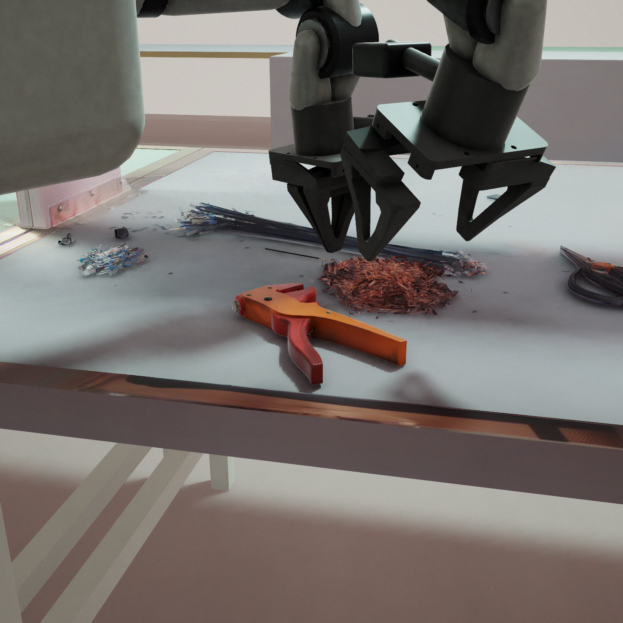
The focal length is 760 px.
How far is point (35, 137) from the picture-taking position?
0.235 metres

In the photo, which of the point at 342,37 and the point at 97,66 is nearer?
the point at 97,66

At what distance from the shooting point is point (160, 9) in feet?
1.860

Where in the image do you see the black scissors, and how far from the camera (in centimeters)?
(615, 272), 76.0 centimeters

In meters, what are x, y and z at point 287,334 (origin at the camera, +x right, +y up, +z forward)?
(-0.020, -0.019, 0.628)

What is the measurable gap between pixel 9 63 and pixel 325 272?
0.576 metres

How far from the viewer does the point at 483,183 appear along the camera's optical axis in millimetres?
491

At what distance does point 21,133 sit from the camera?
230 mm

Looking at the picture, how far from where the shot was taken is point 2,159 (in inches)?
9.03

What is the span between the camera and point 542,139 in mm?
505

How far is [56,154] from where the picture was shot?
0.243 metres

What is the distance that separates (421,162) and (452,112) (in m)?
0.037

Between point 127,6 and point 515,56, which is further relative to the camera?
point 515,56

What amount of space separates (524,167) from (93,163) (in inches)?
13.07

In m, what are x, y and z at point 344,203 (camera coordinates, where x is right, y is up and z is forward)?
(0.032, 0.106, 0.746)

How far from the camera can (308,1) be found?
637 millimetres

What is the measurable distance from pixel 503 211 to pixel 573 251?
320 mm

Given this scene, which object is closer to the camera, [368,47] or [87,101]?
[87,101]
